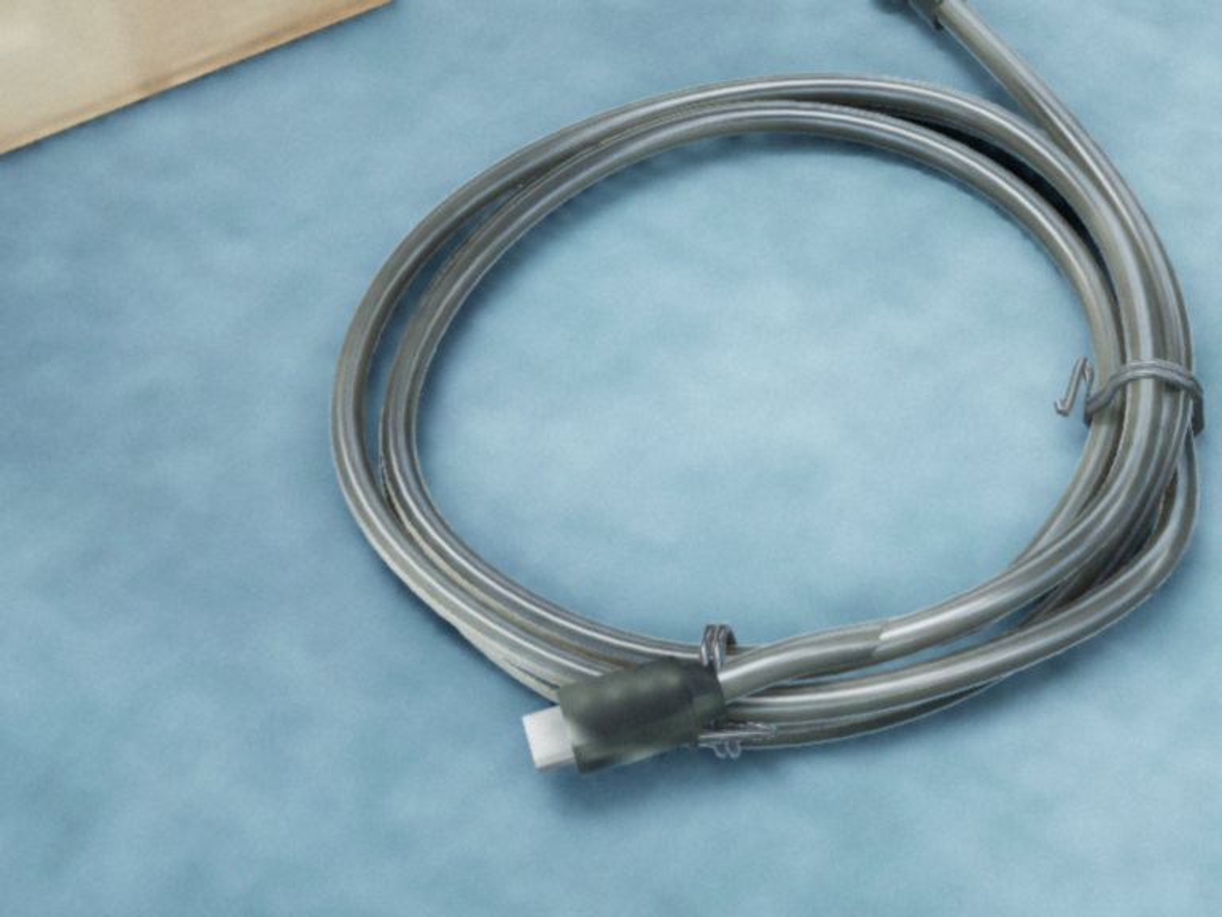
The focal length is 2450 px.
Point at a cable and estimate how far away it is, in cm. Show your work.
Position in the image: (1132, 432)
Opposite edges: (383, 559), (1169, 258)
Size in the image = √((1169 − 383)² + (559 − 258)²) = 842 px
True size ≈ 10.8 cm
Distance from the camera = focal length × true size / size in the image = 2450 × 10.8 / 842 = 31.4 cm
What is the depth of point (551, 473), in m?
0.321
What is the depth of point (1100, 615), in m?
0.286
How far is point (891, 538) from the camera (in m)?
0.308
